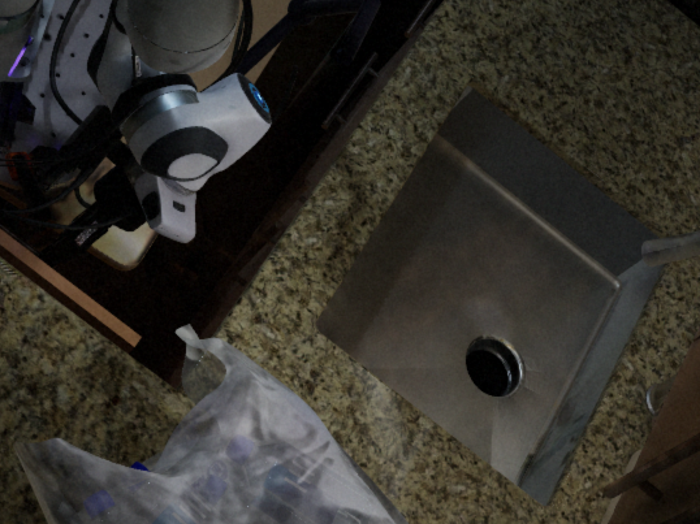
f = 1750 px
Need depth of the surface at x=327, y=198 from the camera. Tell me briefly.
=> Maybe 7.5 feet.
Estimate how far the surface at x=396, y=263 lies from the surface at x=14, y=334 in the physical scene. Tell me briefly.
=> roughly 2.2 feet
Calculate the distance from the surface at x=327, y=198 to the surface at x=409, y=388. Tell me briefly.
=> Approximately 1.0 feet.
Next: the surface at x=14, y=334 or the surface at x=409, y=388, which is closer to the camera? Tell me briefly.
=> The surface at x=14, y=334 is the nearer one.
What's the spatial distance between the surface at x=193, y=91 and the surface at x=457, y=265? Tell me briefly.
=> 2.3 feet or so.
Which of the surface at x=396, y=263 and the surface at x=193, y=91 is at the front, depth-wise? Tell me briefly.
=> Looks like the surface at x=193, y=91.
